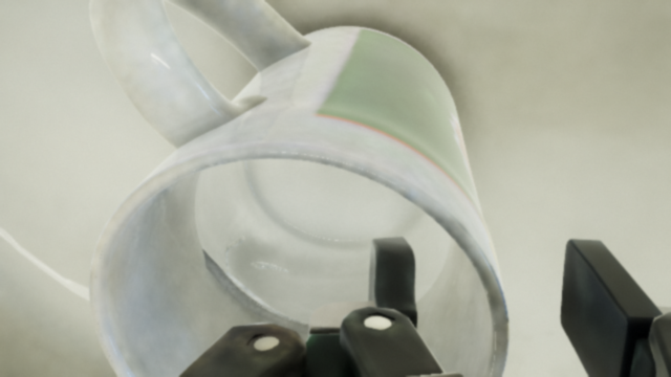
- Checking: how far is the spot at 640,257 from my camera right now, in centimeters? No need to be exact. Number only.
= 26
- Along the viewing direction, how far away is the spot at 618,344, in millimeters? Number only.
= 137
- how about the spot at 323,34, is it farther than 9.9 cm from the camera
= yes
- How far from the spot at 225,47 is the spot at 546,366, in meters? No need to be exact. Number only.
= 0.16
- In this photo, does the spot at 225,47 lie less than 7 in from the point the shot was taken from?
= no
